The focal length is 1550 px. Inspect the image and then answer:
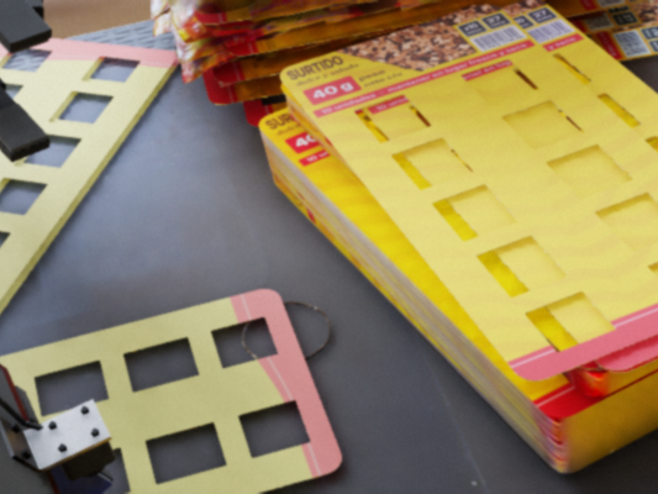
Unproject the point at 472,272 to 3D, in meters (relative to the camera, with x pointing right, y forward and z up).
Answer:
(0.078, 0.850, -0.014)

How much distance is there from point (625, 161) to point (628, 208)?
42 mm

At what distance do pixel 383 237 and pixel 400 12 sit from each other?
23.9 cm

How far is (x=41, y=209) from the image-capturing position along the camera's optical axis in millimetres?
1059

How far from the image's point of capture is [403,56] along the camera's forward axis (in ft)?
3.354

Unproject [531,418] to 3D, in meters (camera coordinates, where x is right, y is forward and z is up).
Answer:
(0.107, 0.822, -0.091)

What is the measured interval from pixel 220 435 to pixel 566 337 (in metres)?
0.207

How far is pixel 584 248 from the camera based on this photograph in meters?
0.856

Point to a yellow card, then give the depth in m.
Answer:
(220,393), 0.906 m

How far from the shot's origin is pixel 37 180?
1085 millimetres

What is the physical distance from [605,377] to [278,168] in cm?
31.7

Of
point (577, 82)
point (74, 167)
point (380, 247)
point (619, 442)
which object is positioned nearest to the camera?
point (619, 442)

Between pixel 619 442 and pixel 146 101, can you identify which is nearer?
pixel 619 442

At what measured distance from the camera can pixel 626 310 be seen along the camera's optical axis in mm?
815

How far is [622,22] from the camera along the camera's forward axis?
1135 millimetres

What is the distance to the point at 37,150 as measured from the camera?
0.995m

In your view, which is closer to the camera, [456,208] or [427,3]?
[456,208]

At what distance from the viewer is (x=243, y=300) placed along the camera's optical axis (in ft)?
3.172
